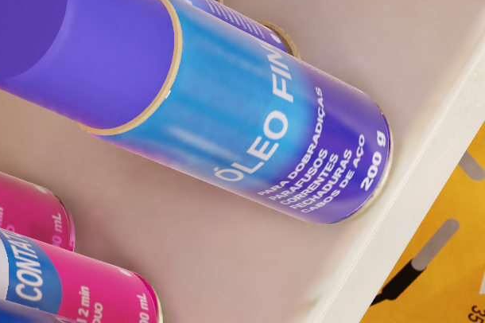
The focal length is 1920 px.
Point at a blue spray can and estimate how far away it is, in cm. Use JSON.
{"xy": [246, 144], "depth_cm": 69.0}
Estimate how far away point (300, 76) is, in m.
0.714
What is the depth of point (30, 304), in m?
0.739
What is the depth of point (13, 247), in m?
0.743
